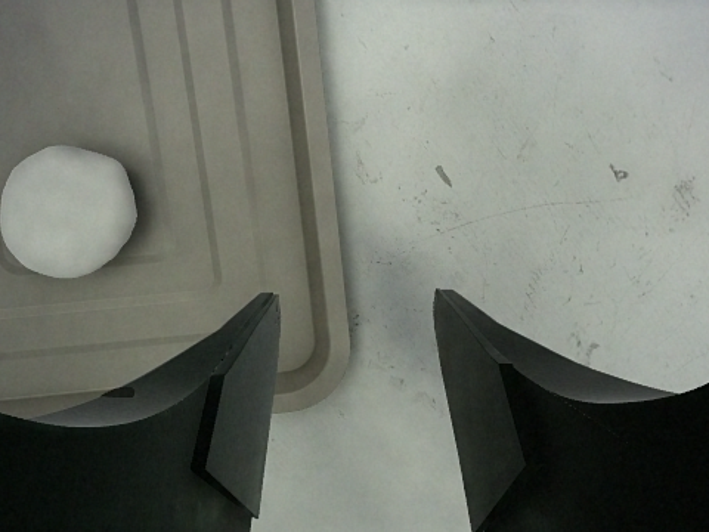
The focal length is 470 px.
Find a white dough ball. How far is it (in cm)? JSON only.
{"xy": [79, 231], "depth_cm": 20.5}
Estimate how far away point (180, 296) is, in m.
0.247
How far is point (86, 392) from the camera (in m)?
0.253
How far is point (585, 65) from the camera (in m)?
0.238
